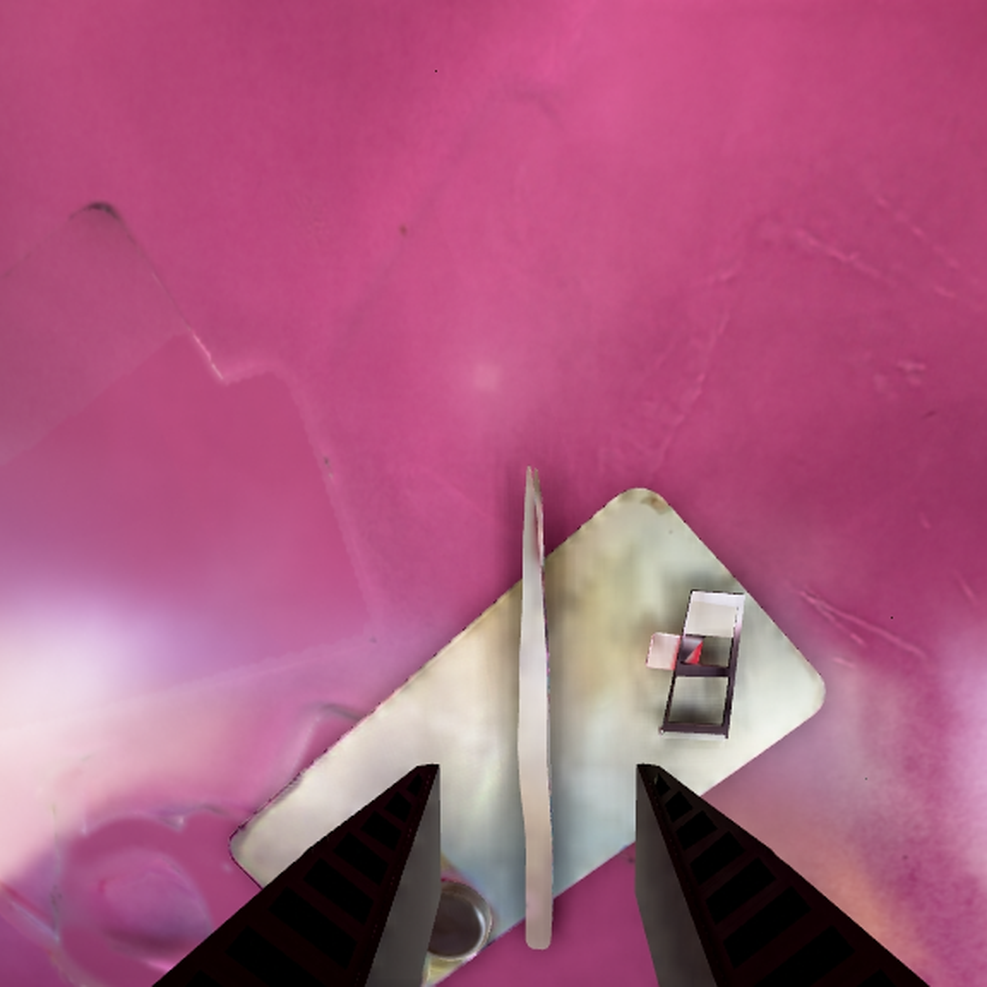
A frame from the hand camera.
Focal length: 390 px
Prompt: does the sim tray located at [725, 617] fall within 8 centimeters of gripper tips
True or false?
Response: true

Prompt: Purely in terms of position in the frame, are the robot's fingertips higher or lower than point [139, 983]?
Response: higher

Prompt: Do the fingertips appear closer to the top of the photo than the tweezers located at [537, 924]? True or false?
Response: true

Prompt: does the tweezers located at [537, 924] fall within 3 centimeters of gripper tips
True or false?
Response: false

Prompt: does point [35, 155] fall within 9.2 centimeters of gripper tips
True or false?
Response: false

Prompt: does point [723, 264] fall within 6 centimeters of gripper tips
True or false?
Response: false

